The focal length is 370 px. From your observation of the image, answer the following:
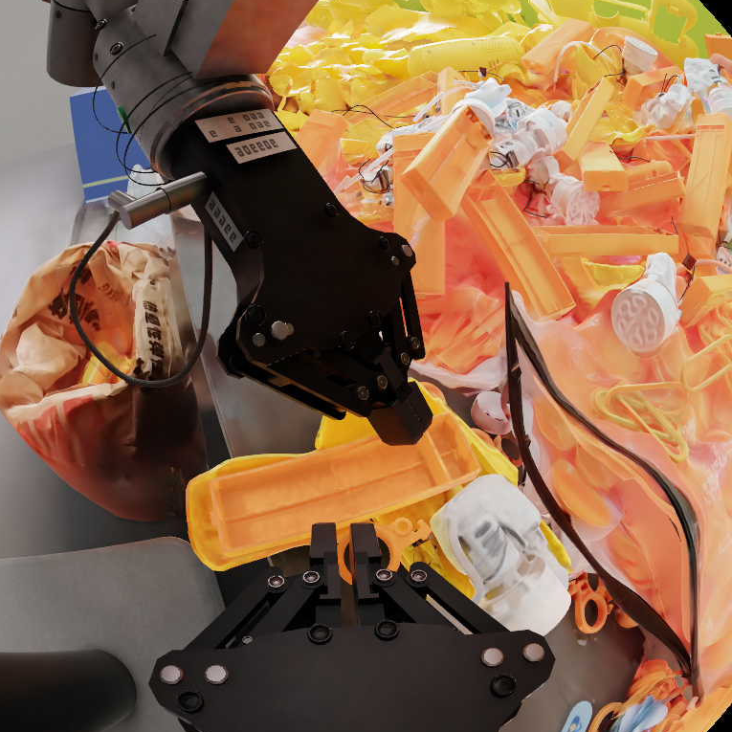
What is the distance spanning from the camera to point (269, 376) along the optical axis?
4.61 inches

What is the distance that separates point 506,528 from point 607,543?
83 millimetres

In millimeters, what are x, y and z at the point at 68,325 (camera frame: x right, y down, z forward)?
(-607, -87, 572)

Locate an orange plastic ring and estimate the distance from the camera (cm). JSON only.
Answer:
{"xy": [393, 543], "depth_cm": 12.2}

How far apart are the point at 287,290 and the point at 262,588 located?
8.8 cm

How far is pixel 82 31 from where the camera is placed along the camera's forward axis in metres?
0.079

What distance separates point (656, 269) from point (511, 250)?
0.306 ft

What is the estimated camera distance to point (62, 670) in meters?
0.190

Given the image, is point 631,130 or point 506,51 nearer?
point 631,130

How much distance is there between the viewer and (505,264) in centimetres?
19.7

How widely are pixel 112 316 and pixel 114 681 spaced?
24.69 inches

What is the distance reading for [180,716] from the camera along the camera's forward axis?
0.135 feet

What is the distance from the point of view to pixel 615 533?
0.497 ft

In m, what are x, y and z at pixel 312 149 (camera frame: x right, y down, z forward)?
(-0.037, -0.170, 0.250)

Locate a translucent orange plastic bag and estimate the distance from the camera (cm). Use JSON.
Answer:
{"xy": [697, 357], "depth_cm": 14.4}

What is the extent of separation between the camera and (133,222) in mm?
88

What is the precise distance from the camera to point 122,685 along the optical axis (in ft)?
0.916

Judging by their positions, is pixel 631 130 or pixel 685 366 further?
pixel 631 130

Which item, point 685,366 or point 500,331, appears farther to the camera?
point 500,331
